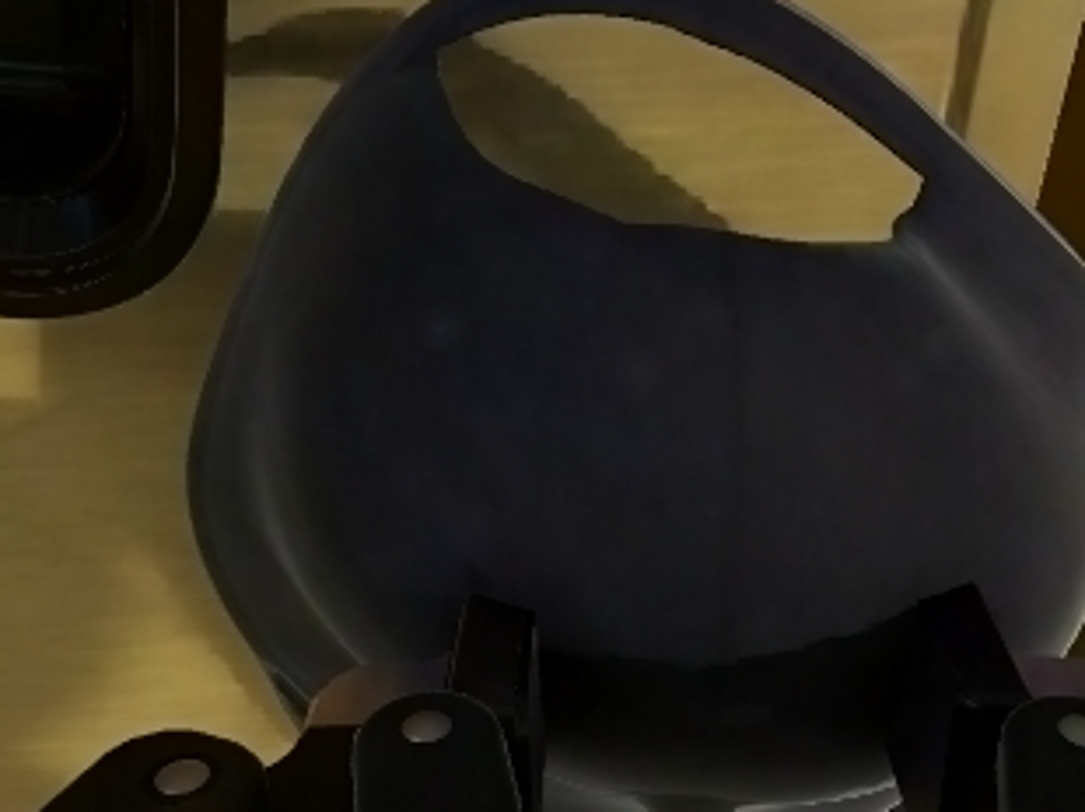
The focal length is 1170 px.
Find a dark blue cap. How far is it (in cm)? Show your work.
Pixel: (719, 789)
Endpoints: (304, 140), (903, 678)
Size in the image = √((903 - 304)² + (678 - 140)²) = 805 px
True size ≈ 9.4 cm
Depth = focal length · true size / size in the image = 1170 · 9.4 / 805 = 13.7 cm
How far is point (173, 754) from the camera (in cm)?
9.0
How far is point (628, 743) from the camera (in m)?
0.12
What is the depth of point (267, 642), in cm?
22.6
